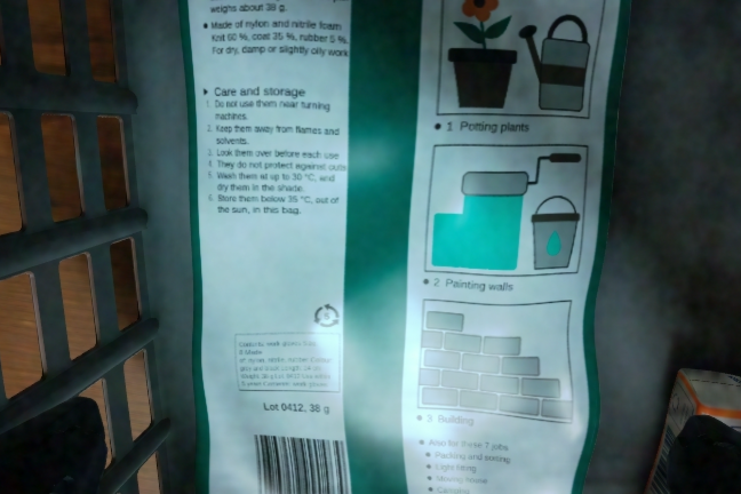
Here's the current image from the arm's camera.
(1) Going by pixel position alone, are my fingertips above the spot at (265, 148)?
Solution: No
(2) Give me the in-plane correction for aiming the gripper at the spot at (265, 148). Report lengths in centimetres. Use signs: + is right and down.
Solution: (-4.0, -1.8)
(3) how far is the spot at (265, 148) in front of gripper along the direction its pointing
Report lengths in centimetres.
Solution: 10.0
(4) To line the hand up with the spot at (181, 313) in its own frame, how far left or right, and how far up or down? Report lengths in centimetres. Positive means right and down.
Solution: (-7.3, 4.1)
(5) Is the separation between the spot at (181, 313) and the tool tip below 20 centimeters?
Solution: Yes
